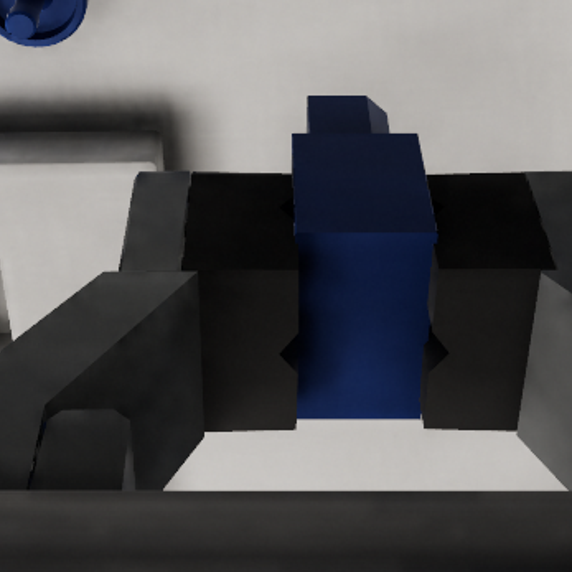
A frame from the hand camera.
Please compare the spot at pixel (496, 274) and the spot at pixel (480, 91) and say which is nearer to the camera.
The spot at pixel (496, 274)
Estimate the distance between the camera and the spot at pixel (371, 121).
118 millimeters
At what distance from the camera does the spot at pixel (236, 426) appear?
107 millimeters
